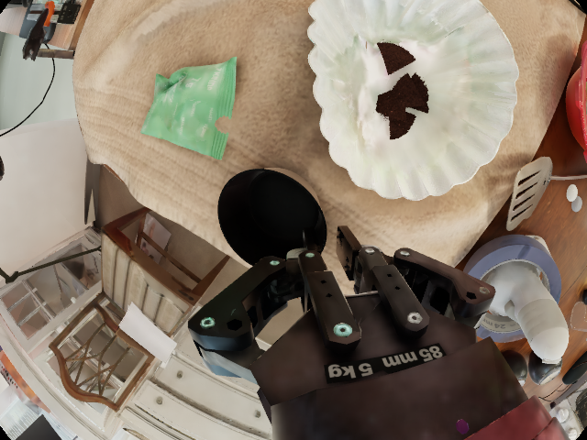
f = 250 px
| gap fingertips the green packet | 14.7 cm |
| the spot at (360,203) left/right of gripper | right |
| claw alignment to the spot at (292,186) | left 1.9 cm and up 2.8 cm |
| the spot at (432,113) relative offset (hand frame) | right 8.4 cm, up 9.4 cm and forward 1.1 cm |
| the spot at (360,203) depth along approach from the fingertips | 3.0 cm |
| jaw tips to the spot at (292,186) forward along the tool axis | 4.5 cm |
